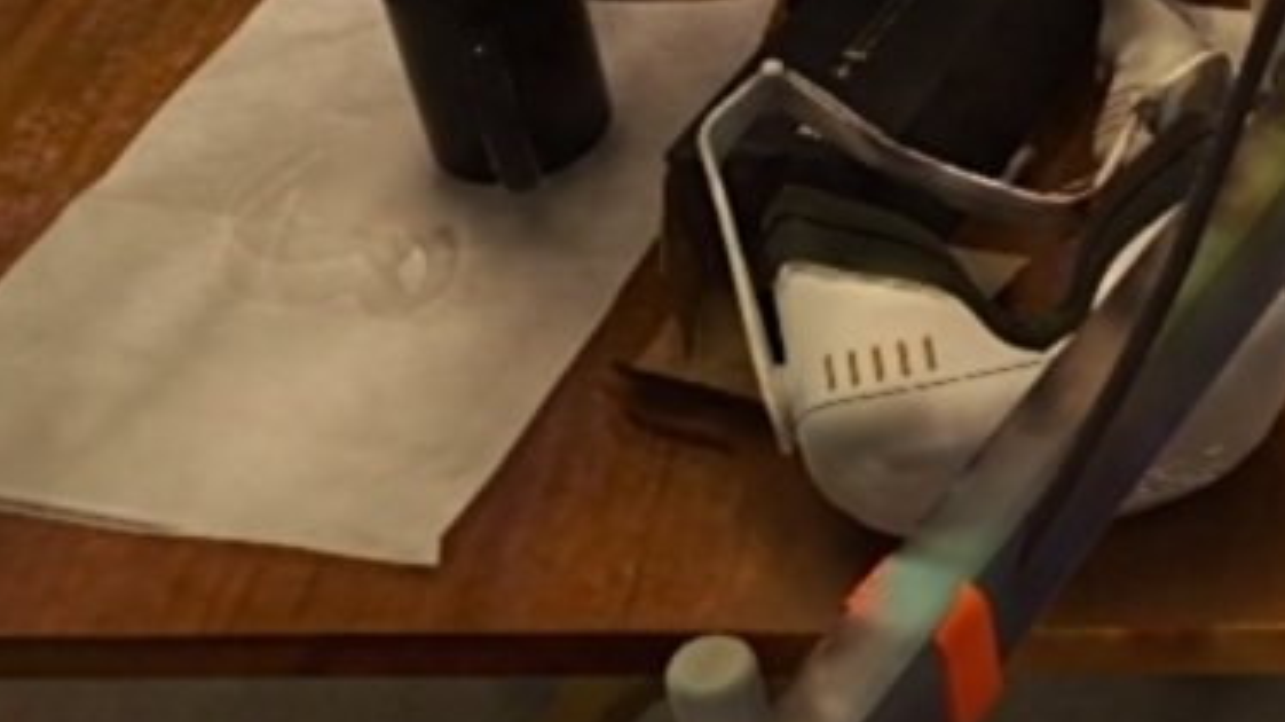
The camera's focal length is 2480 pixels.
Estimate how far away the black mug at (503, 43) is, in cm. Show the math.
Physical span ≈ 8.1 cm
Opposite edges: (405, 76), (590, 16)
Apparent span = √((590 − 405)² + (76 − 16)²) = 194 px
Depth = focal length × physical span / apparent span = 2480 × 8.1 / 194 = 103.5 cm
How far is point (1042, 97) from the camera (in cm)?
103.7
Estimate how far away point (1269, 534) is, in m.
0.828
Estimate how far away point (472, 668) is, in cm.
86.0
